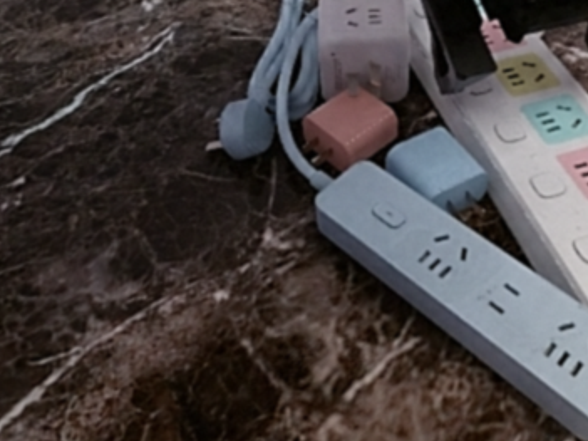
Of the two, the blue power strip at [493, 294] and the small pink block at [350, 123], which one is farther back?
Answer:
small pink block
Of the two, point [533, 220] and point [211, 227], which one is farther back?
Answer:
point [211, 227]
Of the two, the white cube plug at [361, 34] and point [195, 51], which one is farther back?
Answer:
point [195, 51]
Of the two, point [213, 374] and point [49, 267], which one is farther back?
Answer:
point [49, 267]
What is the depth value of point [473, 153]? Use mm. Just the number.
Answer:
361
